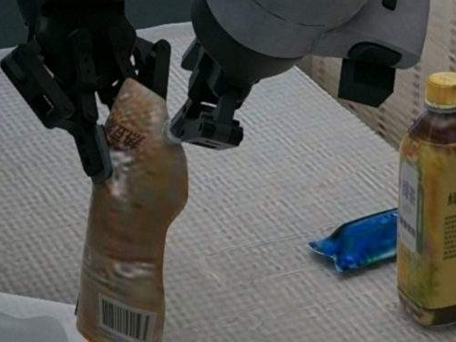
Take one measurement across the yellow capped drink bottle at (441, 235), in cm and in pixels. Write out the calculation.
Physical size ≈ 18.3 cm
Edge pixels: (439, 326), (444, 108)
Apparent size = √((444 - 439)² + (326 - 108)²) = 218 px
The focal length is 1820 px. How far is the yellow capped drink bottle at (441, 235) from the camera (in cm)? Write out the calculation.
Distance from the camera = focal length × physical size / apparent size = 1820 × 18.3 / 218 = 152.8 cm
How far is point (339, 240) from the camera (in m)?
1.565
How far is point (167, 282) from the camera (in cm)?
153.2
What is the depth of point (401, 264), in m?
1.478
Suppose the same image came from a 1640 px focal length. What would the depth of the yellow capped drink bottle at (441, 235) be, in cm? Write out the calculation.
Distance from the camera = focal length × physical size / apparent size = 1640 × 18.3 / 218 = 137.7 cm
